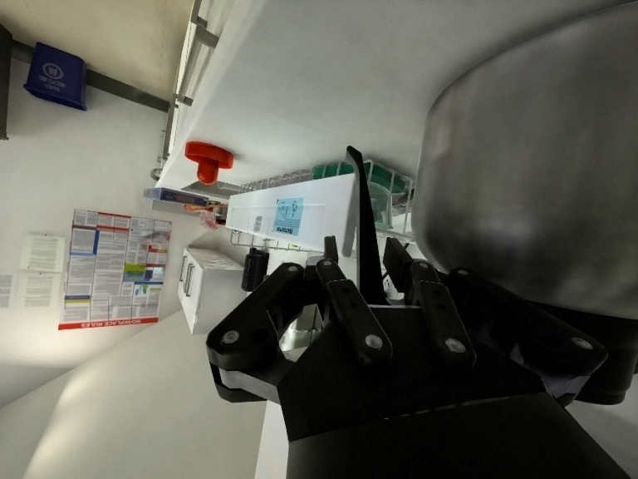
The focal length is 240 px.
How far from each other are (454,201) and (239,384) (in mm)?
133

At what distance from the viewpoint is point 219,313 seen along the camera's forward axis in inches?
66.21

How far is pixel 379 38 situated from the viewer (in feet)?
0.418

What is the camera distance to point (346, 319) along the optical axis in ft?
0.272

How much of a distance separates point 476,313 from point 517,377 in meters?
0.053

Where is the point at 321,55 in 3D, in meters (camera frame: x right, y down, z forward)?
(0.001, -0.114, 0.146)

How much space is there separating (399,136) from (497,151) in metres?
0.138

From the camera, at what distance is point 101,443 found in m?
1.247

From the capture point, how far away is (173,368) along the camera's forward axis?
1.624m

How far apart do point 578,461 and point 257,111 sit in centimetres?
27.4

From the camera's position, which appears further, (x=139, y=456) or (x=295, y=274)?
(x=139, y=456)

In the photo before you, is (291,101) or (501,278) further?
(291,101)

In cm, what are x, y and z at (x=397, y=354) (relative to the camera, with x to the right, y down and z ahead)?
(2.6, 3.8, 7.7)

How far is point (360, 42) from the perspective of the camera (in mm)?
132

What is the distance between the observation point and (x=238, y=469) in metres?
0.951

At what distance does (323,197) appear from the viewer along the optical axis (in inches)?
12.34

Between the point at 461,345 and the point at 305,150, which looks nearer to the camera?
the point at 461,345
